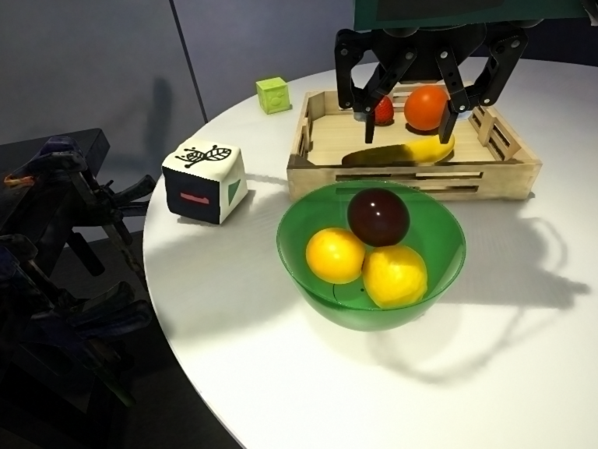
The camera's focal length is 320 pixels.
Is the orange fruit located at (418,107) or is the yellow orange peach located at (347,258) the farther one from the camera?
the orange fruit
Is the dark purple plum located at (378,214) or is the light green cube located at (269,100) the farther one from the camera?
the light green cube
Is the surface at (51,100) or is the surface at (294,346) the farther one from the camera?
the surface at (51,100)
